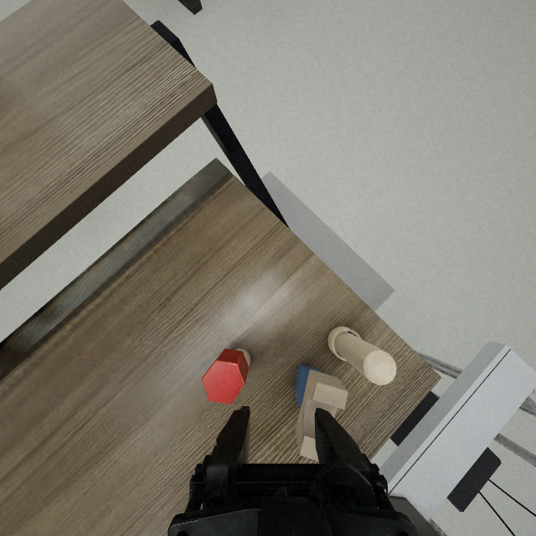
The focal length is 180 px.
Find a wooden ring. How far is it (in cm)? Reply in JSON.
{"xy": [332, 338], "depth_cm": 23.9}
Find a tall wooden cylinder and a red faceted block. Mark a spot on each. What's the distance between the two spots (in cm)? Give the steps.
Tall wooden cylinder: pixel (383, 367), depth ~ 16.4 cm
Red faceted block: pixel (217, 382), depth ~ 18.2 cm
Difference in the image plane ~ 15.4 cm
Depth difference = 18.2 - 16.4 = 1.8 cm
Total distance = sqrt(difference in the image plane**2 + depth difference**2) = sqrt(15.4**2 + 1.8**2) = 15.5 cm
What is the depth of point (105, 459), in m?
0.236
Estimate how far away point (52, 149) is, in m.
0.146
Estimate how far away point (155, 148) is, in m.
0.157
